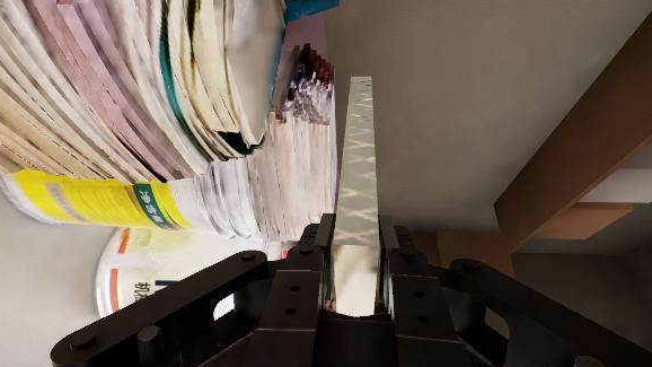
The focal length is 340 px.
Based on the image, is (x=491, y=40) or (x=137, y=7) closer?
(x=137, y=7)

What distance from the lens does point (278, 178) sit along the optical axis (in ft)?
1.544

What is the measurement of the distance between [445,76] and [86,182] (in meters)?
1.302

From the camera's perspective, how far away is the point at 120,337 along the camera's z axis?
0.244ft

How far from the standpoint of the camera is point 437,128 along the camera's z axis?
1.671 m

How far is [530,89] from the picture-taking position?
1.447 m

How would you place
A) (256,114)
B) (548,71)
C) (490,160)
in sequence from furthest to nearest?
(490,160) → (548,71) → (256,114)

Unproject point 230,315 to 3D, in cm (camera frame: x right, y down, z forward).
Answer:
(-3.2, 4.4, 11.3)

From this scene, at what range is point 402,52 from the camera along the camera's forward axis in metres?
1.307

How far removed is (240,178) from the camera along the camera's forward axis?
46.1cm

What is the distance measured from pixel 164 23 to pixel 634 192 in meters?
1.928

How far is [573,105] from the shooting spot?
4.975ft

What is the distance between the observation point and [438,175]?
6.662ft

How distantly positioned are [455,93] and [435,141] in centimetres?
33.3

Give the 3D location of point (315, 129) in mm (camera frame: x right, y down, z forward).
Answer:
(-13, -67, 427)

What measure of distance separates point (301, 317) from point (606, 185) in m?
1.827

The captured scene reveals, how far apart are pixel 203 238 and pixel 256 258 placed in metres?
0.655

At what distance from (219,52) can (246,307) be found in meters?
0.199

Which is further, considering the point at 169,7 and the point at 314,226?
the point at 169,7

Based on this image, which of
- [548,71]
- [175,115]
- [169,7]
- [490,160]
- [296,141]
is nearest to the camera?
[169,7]

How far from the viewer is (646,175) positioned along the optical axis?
54.79 inches

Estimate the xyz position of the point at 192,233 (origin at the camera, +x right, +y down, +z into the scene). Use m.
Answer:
(-0.288, 0.107, 0.732)

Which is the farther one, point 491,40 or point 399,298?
point 491,40
